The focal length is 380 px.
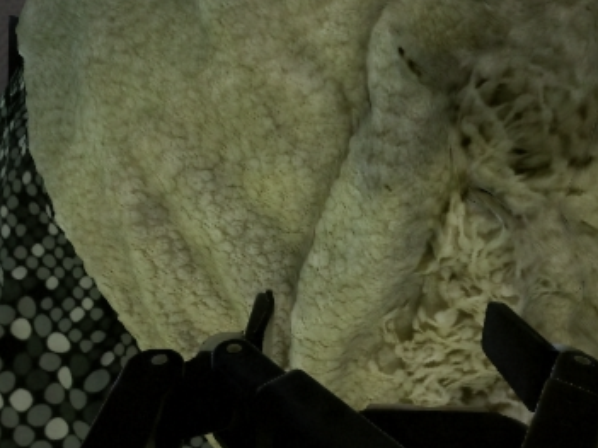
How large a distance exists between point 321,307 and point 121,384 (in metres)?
0.193

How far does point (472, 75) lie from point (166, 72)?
0.223 m

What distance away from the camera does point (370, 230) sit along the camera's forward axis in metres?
0.243

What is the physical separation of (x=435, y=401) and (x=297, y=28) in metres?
0.294

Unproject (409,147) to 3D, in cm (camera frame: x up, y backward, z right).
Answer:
(4.6, -22.0, 6.6)

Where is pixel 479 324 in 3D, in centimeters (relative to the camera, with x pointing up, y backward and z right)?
(-6.9, -26.4, 12.7)

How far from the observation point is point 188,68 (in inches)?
11.60

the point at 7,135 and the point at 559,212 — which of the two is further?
the point at 7,135

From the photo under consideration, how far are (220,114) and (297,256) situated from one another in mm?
129

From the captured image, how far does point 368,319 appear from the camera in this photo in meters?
0.288

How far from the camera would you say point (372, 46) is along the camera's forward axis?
233 mm

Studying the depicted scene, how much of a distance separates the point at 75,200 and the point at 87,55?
0.121 m

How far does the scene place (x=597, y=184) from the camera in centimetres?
26.0

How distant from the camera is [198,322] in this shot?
35.1 cm

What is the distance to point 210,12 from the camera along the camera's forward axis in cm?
26.0

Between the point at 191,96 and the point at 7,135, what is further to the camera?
the point at 7,135

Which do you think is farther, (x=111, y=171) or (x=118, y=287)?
(x=118, y=287)

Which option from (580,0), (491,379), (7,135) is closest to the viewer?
(580,0)

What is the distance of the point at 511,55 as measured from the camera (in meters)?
0.215

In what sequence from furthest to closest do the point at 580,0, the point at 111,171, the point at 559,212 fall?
1. the point at 111,171
2. the point at 559,212
3. the point at 580,0

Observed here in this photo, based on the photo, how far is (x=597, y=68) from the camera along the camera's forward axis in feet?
0.699

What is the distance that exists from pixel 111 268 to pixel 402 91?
28.8cm

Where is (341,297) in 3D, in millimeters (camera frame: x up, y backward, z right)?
(-50, -271, 31)
